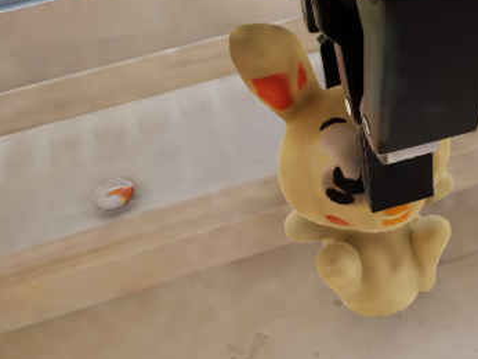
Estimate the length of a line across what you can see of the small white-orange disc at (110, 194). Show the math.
Real size ≈ 1.6 cm
Edge pixels: (94, 200), (132, 187)
Size in the image = sqrt((132 - 94)^2 + (200 - 187)^2) = 40 px
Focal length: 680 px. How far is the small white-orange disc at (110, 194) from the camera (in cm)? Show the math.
Depth = focal length * real size / size in the image = 680 * 1.6 / 40 = 27.2 cm
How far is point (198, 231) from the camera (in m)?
0.281
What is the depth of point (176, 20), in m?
0.320
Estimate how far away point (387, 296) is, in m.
0.254
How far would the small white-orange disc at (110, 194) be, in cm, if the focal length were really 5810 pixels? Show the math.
Depth = focal length * real size / size in the image = 5810 * 1.6 / 40 = 232.4 cm
